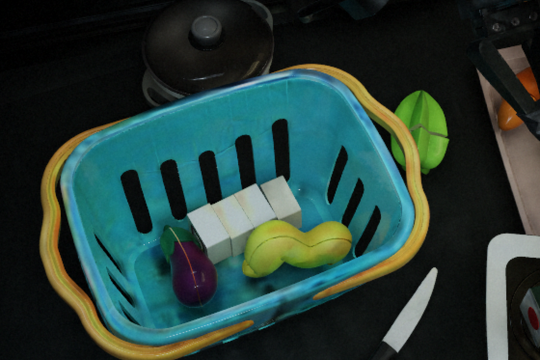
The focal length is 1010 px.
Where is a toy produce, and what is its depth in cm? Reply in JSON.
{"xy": [312, 251], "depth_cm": 82.8}
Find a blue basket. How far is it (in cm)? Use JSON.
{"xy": [87, 187], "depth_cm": 77.0}
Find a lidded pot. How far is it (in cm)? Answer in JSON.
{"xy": [191, 29], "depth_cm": 87.7}
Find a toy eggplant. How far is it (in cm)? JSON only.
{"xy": [196, 273], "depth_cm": 80.6}
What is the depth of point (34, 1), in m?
1.00
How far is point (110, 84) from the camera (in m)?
0.95
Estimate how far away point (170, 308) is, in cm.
82.9
